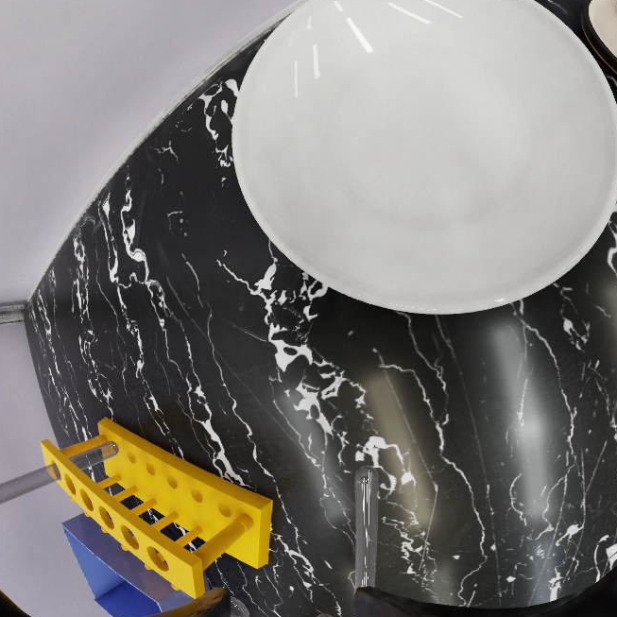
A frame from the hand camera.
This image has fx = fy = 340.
alignment move for the white round plate near (473, 148), in m? Tell me briefly.
Jog 0.099 m right and 0.172 m up.
In the end effector's frame, what displacement reaches the spot at pixel (107, 158), in m? Tell me briefly.
0.205 m left, 0.252 m up and 0.287 m forward, gripper frame.
Are your fingers closer to the clear glass tube near (8, 489) or the yellow test tube rack near (239, 508)? Tell me briefly.
Go with the yellow test tube rack.
Does the spot at pixel (525, 326) lie on the left-hand or right-hand side of the gripper? Tell me briefly.
Pretty sure it's right.
Looking at the wrist camera feed, what's the up/down separation between the spot at pixel (525, 326) and the gripper's pointing line, in m? Tell me briefly.
Approximately 0.078 m up.
For alignment with the spot at pixel (583, 299), how should the TCP move sideways and vertically in the tool frame, in m? Reply in plain English.
Needs 0.155 m right and 0.096 m up to point at the spot at pixel (583, 299).
how far till the fingertips are even with the white round plate near (473, 148)
Use m. Tell me briefly.
0.079 m more.
